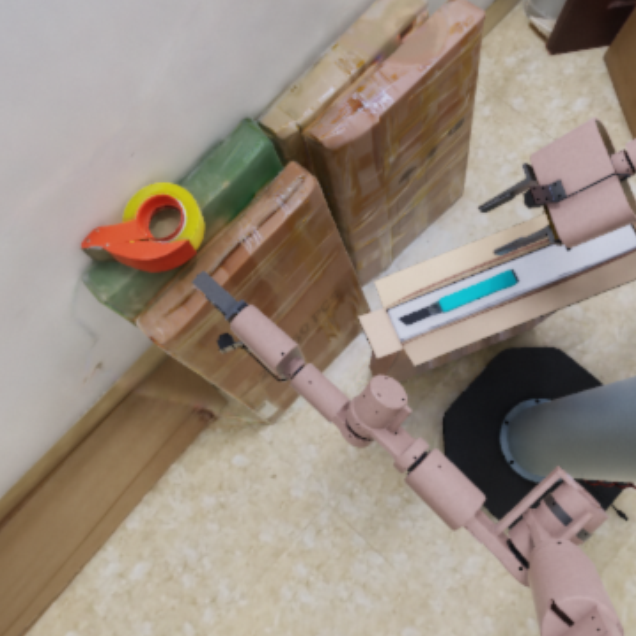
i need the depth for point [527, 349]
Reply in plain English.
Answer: Roughly 157.9 centimeters from the viewpoint.
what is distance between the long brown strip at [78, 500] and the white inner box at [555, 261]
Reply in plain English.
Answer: Looks like 130.0 centimeters.
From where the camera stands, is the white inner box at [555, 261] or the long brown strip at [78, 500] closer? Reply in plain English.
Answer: The white inner box, I think.
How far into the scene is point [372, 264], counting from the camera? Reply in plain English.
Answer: That's 159.5 centimeters.
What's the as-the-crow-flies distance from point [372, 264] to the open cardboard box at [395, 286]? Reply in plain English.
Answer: 60.5 centimeters
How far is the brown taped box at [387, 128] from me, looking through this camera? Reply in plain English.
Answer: 114.0 centimeters or so.
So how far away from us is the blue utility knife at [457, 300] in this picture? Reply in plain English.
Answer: I'd say 98.3 centimeters.
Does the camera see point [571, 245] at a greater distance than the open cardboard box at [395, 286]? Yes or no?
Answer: no
